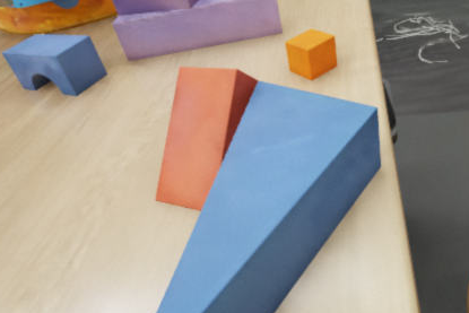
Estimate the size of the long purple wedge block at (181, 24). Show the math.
Actual span ≈ 14.7 cm
Edges: (117, 36), (277, 7)
Span in pixels = √((277 - 117)² + (36 - 7)²) = 163 px
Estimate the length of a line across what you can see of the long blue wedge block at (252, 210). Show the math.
Actual span ≈ 5.4 cm
Edges: (209, 192), (324, 242)
Span in pixels = √((324 - 209)² + (242 - 192)²) = 125 px
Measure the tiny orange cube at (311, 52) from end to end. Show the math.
Actual span ≈ 3.7 cm
Edges: (308, 30), (316, 78)
Span in pixels = √((316 - 308)² + (78 - 30)²) = 49 px
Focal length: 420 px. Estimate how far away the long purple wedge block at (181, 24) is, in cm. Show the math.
Depth = focal length · actual span / span in pixels = 420 · 14.7 / 163 = 37.9 cm
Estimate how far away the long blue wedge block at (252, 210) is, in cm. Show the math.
Depth = focal length · actual span / span in pixels = 420 · 5.4 / 125 = 18.1 cm
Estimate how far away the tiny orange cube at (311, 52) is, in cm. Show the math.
Depth = focal length · actual span / span in pixels = 420 · 3.7 / 49 = 31.7 cm
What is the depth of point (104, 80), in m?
0.37
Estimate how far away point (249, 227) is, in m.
0.15
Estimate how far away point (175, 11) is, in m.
0.36
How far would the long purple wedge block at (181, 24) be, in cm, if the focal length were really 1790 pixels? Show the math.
Depth = focal length · actual span / span in pixels = 1790 · 14.7 / 163 = 161.4 cm
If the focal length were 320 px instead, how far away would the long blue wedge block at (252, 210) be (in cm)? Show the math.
Depth = focal length · actual span / span in pixels = 320 · 5.4 / 125 = 13.8 cm
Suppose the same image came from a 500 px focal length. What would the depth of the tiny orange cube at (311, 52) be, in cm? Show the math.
Depth = focal length · actual span / span in pixels = 500 · 3.7 / 49 = 37.8 cm
